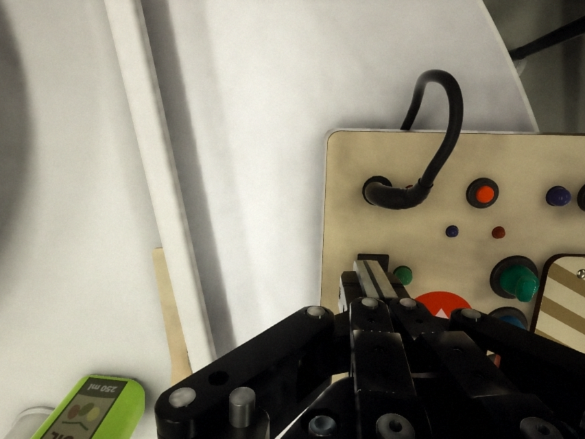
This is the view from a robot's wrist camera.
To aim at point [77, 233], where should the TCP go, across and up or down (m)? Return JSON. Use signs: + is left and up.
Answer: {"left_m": 0.151, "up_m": 0.007}
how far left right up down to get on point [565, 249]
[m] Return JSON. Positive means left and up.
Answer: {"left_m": -0.101, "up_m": 0.008}
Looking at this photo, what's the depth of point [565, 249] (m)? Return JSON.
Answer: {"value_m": 0.183}
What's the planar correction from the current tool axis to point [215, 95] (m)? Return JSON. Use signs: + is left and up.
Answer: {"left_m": 0.071, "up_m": 0.080}
